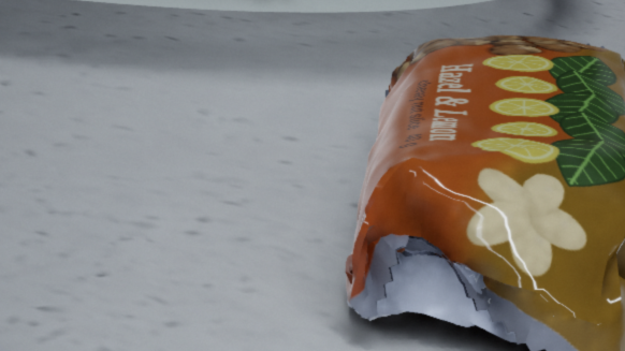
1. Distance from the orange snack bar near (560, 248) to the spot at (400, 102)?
2.3 in
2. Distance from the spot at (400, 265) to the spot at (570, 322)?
1.0 in
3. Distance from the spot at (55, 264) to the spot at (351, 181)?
2.7 in
